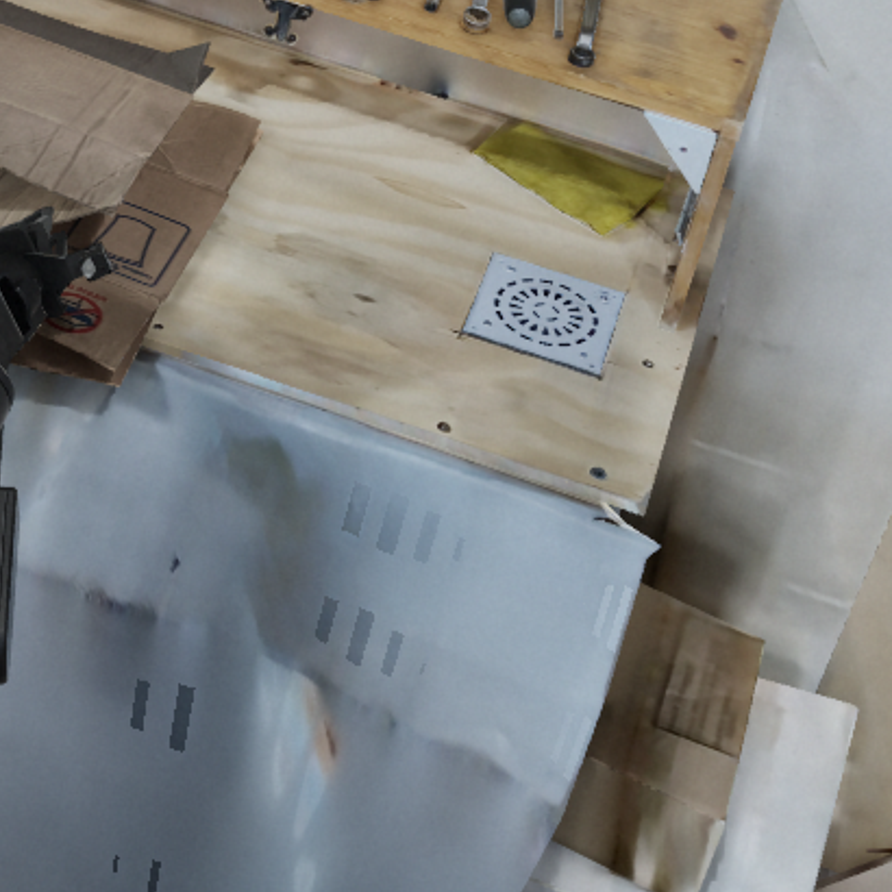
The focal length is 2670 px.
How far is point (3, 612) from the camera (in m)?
2.302
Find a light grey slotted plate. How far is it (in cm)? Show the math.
Location: (503, 294)
Endpoints: (478, 291), (613, 335)
Apparent size = sqrt((613 - 478)**2 + (335 - 291)**2) = 142 px
Physical size ~ 14.9 cm
Depth = focal length * physical size / apparent size = 2670 * 14.9 / 142 = 280.2 cm
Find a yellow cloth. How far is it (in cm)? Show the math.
Location: (562, 168)
Endpoints: (478, 147), (648, 204)
Apparent size = sqrt((648 - 478)**2 + (204 - 147)**2) = 179 px
Physical size ~ 20.2 cm
Depth = focal length * physical size / apparent size = 2670 * 20.2 / 179 = 301.3 cm
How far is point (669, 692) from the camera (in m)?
3.049
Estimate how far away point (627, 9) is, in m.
2.840
